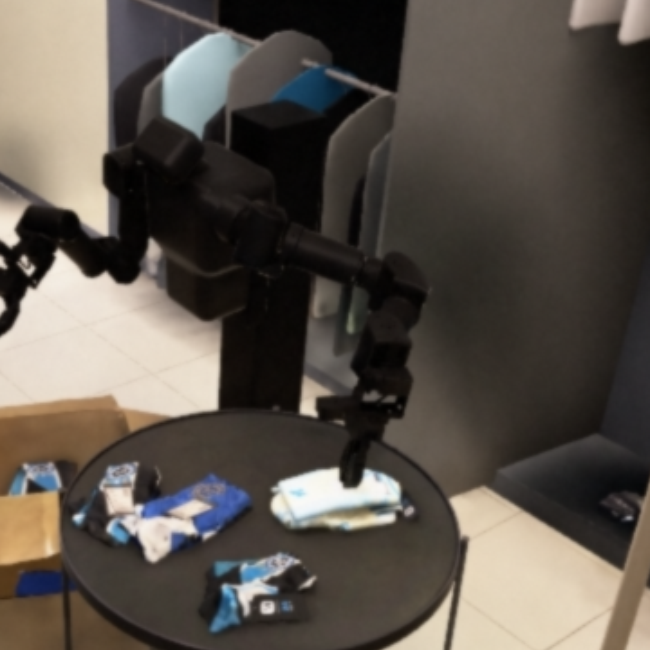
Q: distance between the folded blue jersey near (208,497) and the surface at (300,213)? 2.7 feet
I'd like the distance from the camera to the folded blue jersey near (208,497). 7.6 feet
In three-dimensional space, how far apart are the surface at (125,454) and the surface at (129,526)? 0.9 feet
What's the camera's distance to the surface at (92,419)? 9.4 feet
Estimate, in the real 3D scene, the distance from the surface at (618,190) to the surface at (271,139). 4.1 feet
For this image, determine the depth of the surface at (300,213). 9.4 feet
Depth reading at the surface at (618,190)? 11.5 feet
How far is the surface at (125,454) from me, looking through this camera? 8.1 feet
